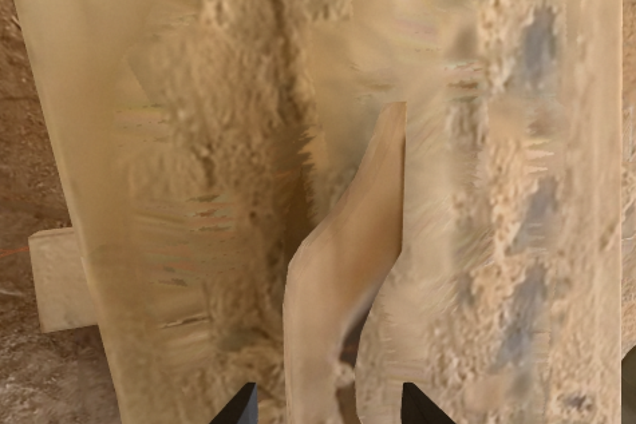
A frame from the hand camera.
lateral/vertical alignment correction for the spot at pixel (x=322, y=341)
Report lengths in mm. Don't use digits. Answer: left two millimetres; up eleven millimetres
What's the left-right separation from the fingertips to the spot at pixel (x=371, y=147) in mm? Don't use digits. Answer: right fifteen millimetres
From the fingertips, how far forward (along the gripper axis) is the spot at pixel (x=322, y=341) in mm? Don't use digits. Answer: fourteen millimetres
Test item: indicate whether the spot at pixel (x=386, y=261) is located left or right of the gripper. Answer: right
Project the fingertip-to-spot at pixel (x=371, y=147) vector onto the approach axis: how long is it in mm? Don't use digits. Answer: forty-two millimetres
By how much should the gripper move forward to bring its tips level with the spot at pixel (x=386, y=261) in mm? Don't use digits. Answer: twenty-two millimetres
